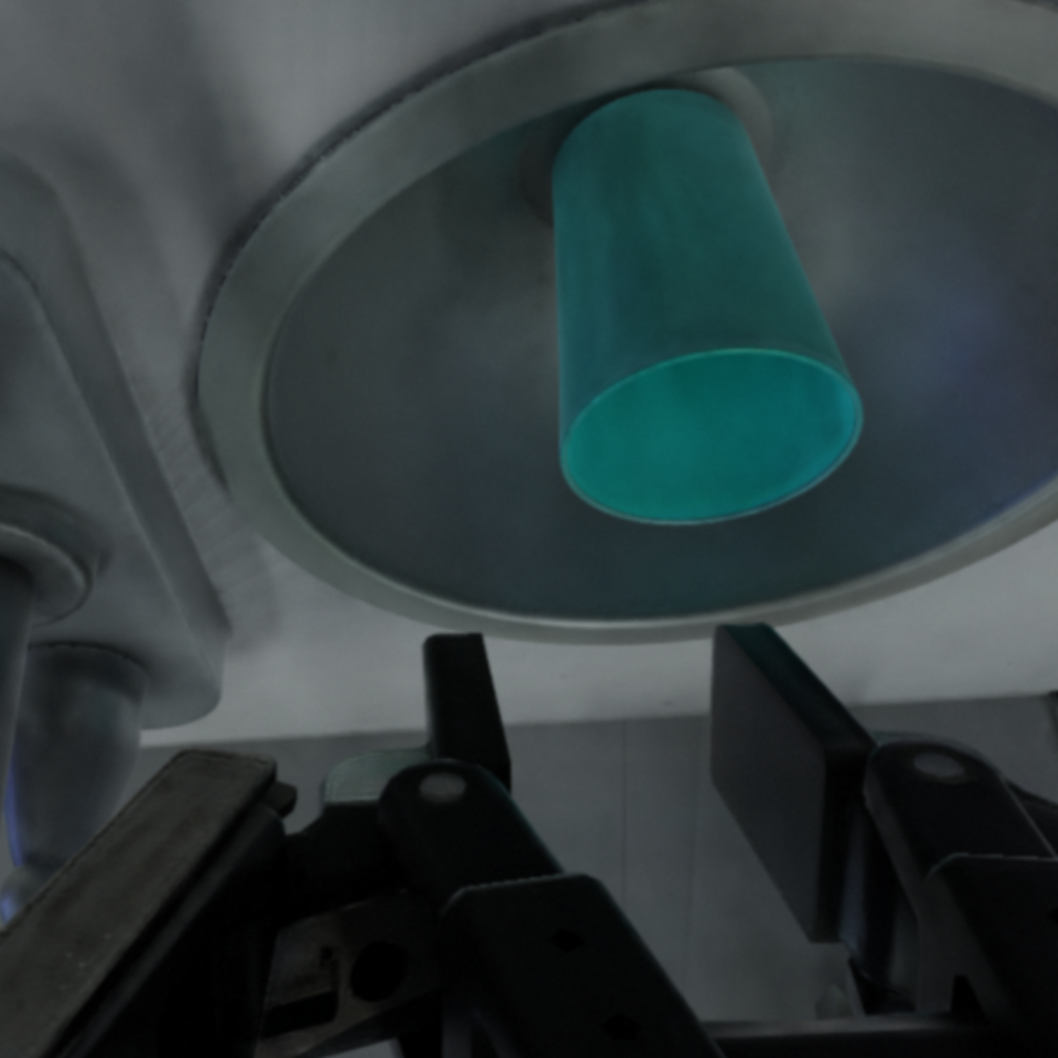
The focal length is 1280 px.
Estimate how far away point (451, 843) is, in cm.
10.7
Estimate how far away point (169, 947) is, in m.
0.10
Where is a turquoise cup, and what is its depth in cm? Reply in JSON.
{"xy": [757, 367], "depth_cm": 23.6}
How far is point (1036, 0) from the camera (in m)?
0.15
